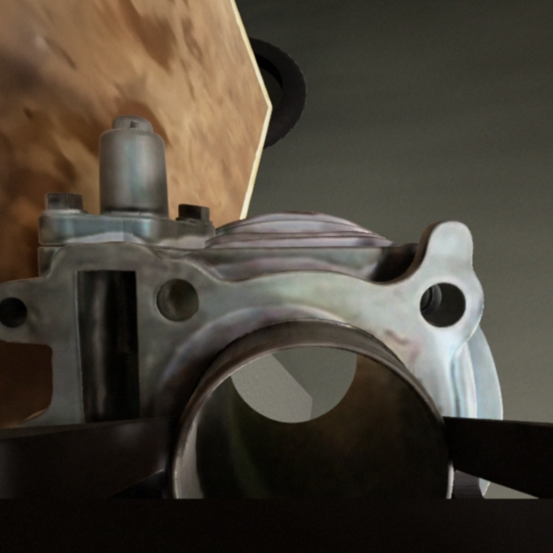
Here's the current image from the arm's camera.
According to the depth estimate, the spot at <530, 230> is 92.6 cm from the camera.
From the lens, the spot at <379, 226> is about 104.4 cm away.
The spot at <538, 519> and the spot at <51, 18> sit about 25.1 cm from each other.
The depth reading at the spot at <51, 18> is 19.9 cm.
